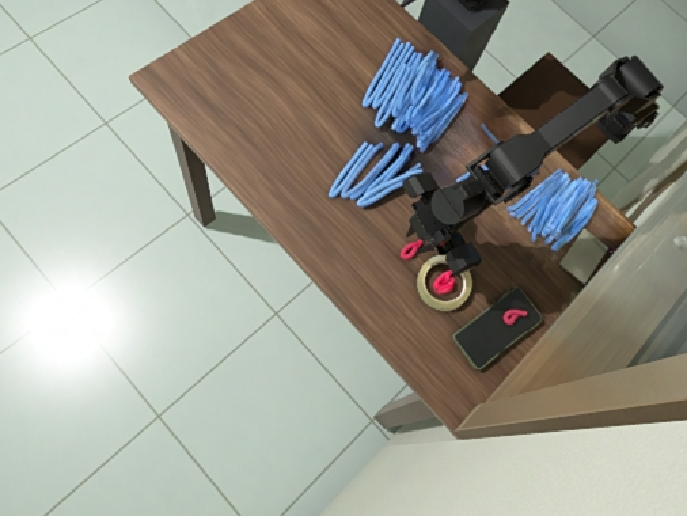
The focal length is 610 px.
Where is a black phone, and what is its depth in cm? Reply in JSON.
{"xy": [479, 341], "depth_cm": 108.7}
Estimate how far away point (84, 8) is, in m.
2.098
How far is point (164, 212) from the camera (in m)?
1.864
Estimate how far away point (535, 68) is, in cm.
176.1
